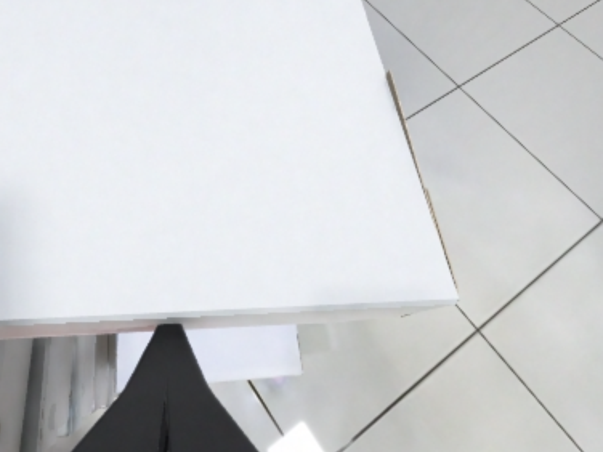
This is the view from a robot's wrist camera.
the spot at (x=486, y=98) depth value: 42.5 in
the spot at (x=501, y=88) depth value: 43.5 in
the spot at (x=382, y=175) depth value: 4.4 in
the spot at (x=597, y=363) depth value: 36.1 in
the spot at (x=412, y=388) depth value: 31.3 in
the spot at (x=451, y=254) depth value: 35.7 in
